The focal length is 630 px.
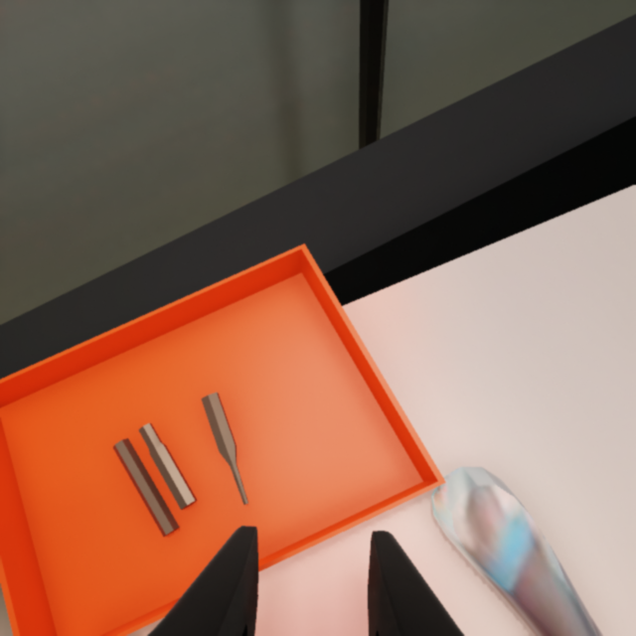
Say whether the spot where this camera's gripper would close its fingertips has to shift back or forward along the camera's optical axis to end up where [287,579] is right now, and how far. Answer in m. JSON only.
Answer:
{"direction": "forward", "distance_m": 0.053}

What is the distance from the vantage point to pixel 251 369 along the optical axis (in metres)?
0.172

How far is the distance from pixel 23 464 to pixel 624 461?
0.158 m

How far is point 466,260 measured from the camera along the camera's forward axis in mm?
181

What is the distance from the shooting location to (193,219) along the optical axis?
509mm

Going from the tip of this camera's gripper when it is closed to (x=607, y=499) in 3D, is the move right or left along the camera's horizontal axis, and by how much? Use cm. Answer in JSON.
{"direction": "right", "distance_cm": 7.5}

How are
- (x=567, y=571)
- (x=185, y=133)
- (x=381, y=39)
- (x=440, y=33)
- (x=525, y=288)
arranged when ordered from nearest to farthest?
(x=567, y=571) < (x=525, y=288) < (x=381, y=39) < (x=185, y=133) < (x=440, y=33)

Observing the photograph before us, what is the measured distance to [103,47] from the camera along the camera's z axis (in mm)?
312

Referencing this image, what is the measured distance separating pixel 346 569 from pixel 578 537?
0.059m

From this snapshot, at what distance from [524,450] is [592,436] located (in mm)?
18

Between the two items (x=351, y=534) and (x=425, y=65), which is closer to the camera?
(x=351, y=534)

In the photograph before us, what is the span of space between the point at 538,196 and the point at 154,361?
0.506ft

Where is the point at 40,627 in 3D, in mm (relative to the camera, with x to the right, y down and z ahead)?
(-66, 74, 151)

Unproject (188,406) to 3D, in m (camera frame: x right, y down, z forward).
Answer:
(-0.035, 0.024, 0.170)

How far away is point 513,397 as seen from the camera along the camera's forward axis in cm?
17.0

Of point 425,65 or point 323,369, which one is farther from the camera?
point 425,65

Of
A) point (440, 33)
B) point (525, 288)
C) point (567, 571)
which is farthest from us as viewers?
point (440, 33)

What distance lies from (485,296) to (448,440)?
42 millimetres

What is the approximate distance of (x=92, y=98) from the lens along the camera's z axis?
0.340 metres

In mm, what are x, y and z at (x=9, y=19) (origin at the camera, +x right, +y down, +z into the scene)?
(-134, -129, 274)

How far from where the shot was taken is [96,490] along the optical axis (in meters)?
0.165

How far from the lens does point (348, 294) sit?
0.231 meters

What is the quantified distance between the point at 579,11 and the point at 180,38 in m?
0.350

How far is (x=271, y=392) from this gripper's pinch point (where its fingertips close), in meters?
0.068

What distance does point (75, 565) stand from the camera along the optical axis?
0.160 metres

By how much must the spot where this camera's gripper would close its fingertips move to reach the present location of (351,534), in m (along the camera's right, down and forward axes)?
(0.009, 0.015, 0.056)

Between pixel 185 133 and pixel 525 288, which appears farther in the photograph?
pixel 185 133
